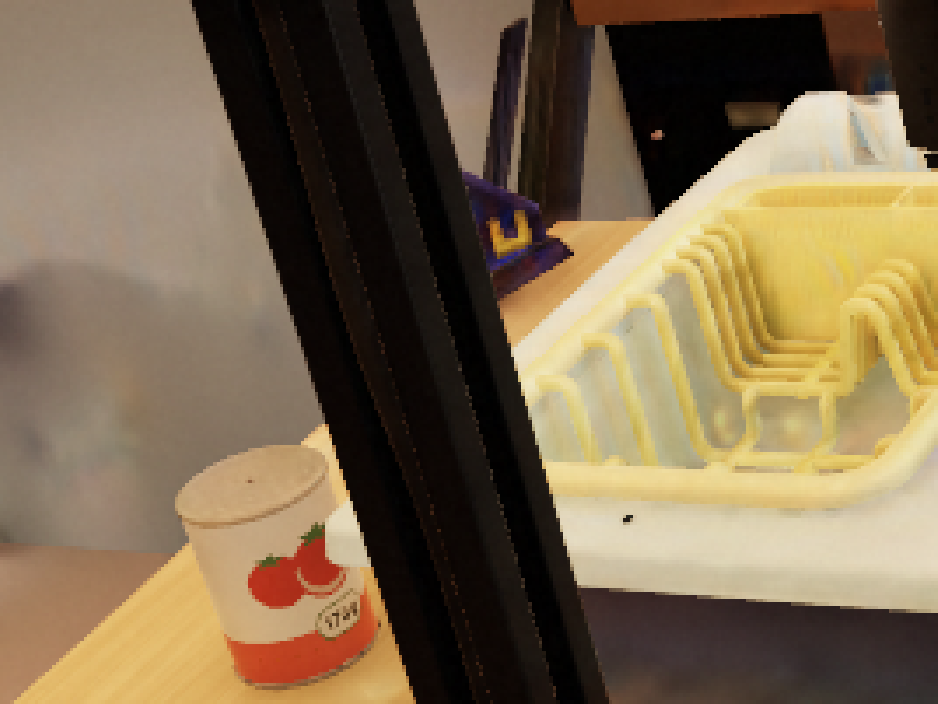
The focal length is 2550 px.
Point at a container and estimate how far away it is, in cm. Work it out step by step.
Pixel: (306, 639)
Opposite edges: (240, 456), (321, 679)
Size in the image = √((321 − 240)² + (679 − 456)²) = 237 px
True size ≈ 7.1 cm
Distance from the camera = focal length × true size / size in the image = 2550 × 7.1 / 237 = 76.4 cm
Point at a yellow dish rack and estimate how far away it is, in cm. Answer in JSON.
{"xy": [890, 271], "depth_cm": 73.7}
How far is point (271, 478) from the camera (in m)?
0.74
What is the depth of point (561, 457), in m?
0.70
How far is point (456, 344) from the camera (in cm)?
35.0
